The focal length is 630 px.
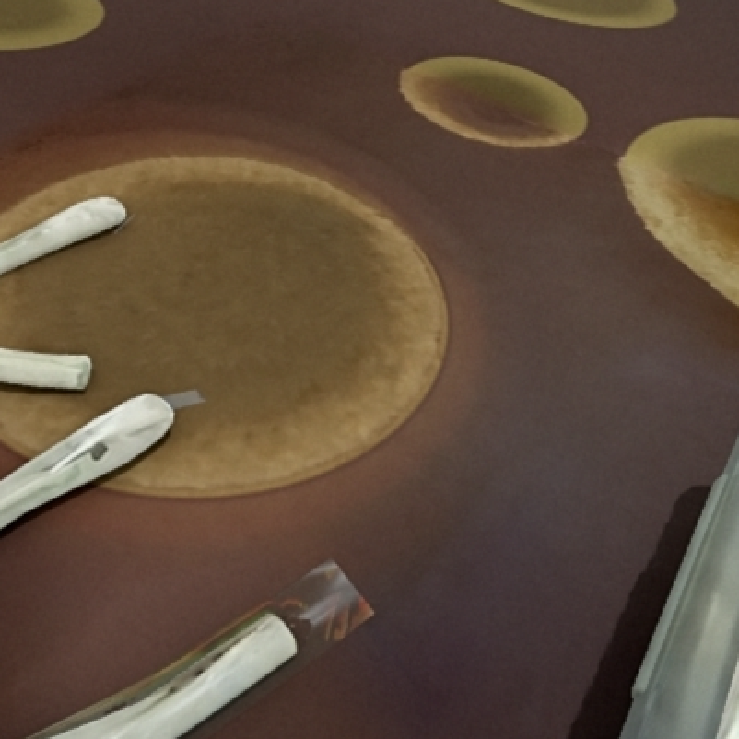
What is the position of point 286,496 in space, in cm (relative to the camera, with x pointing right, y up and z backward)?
(-4.9, -7.4, -35.7)

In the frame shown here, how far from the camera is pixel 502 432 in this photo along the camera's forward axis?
417mm

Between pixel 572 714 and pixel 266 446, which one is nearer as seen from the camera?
pixel 572 714

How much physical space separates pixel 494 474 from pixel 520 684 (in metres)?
0.121

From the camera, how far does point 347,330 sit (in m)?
0.456

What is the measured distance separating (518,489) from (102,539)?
24.1 centimetres

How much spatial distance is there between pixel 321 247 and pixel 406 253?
2.79 inches

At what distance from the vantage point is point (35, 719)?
0.262m

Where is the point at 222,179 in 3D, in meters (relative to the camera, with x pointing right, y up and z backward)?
(-0.134, 0.168, -0.557)

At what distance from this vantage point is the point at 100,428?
1.130 feet

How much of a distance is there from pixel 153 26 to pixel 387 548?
2.299ft

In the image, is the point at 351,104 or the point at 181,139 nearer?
the point at 181,139

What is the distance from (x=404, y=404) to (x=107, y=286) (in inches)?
9.04

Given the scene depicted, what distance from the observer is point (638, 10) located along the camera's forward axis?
3.450ft

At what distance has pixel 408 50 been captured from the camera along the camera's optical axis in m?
0.810

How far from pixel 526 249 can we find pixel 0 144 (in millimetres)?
471

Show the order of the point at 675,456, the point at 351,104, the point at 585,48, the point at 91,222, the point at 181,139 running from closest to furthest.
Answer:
1. the point at 675,456
2. the point at 91,222
3. the point at 181,139
4. the point at 351,104
5. the point at 585,48

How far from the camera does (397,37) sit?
833 mm

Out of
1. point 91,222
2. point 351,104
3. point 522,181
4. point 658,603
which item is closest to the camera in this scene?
point 658,603

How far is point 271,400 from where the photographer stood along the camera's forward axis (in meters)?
0.401

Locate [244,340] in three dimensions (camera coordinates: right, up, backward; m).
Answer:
(-0.089, 0.020, -0.433)

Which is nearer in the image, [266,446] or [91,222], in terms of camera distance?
[266,446]

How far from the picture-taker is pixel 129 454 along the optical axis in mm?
344
